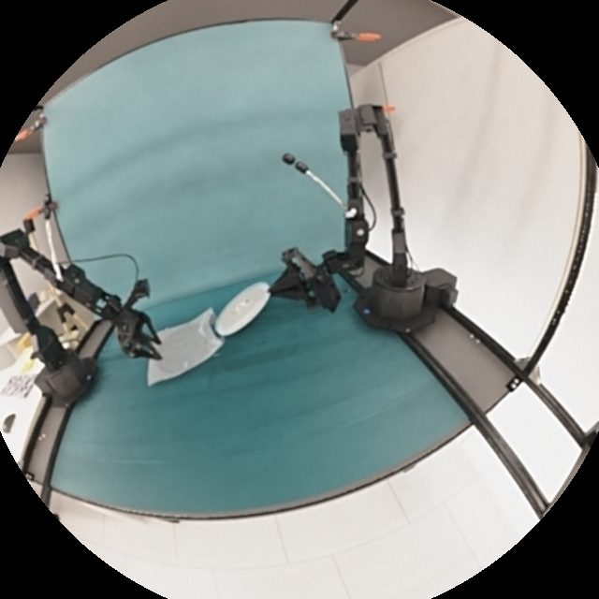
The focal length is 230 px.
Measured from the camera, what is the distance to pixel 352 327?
1.681 ft

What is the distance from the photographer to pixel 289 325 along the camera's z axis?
552mm

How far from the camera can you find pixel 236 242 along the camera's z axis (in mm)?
746

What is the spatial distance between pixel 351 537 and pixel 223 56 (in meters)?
1.789

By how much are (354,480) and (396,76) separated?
1218mm

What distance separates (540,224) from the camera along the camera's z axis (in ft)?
1.003

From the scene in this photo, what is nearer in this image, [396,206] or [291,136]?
[396,206]

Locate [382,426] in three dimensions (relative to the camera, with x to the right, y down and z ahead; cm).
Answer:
(12.9, 19.7, 29.6)

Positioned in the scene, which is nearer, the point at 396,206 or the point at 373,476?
the point at 373,476

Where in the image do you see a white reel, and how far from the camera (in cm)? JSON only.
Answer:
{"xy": [247, 309], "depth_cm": 52.5}

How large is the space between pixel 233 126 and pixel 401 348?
787mm

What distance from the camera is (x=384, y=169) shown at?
89.5 centimetres

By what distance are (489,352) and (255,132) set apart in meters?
0.882

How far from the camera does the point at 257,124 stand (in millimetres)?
566

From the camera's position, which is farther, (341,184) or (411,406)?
(341,184)

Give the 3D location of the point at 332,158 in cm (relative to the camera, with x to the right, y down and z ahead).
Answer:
(11.6, -49.3, 67.8)

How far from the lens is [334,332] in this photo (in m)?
0.505

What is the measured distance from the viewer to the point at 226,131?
1.815 feet
